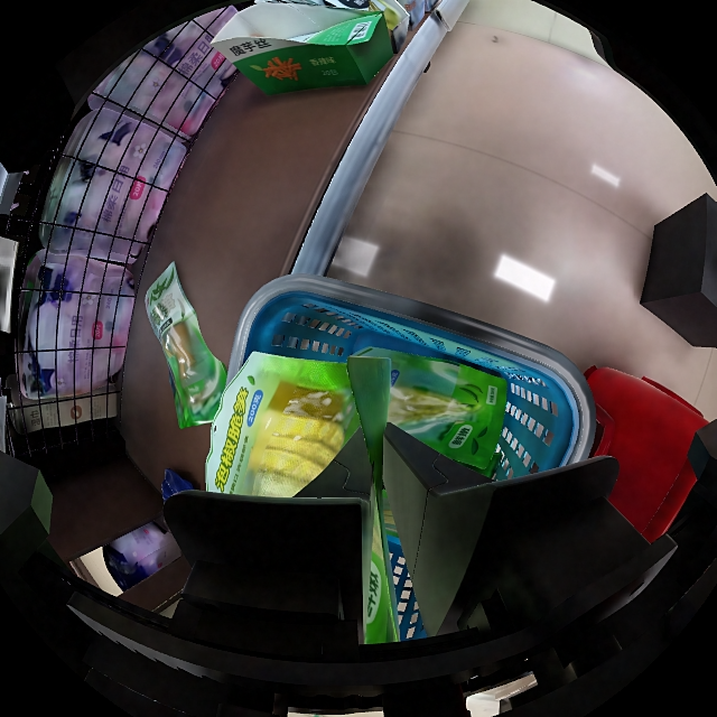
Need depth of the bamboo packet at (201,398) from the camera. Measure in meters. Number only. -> 0.318
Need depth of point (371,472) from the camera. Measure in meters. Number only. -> 0.064
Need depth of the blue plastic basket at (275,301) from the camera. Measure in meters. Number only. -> 0.219
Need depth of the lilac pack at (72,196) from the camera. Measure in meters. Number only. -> 0.215
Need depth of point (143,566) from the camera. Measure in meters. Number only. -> 0.337
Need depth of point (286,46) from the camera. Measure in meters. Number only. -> 0.180
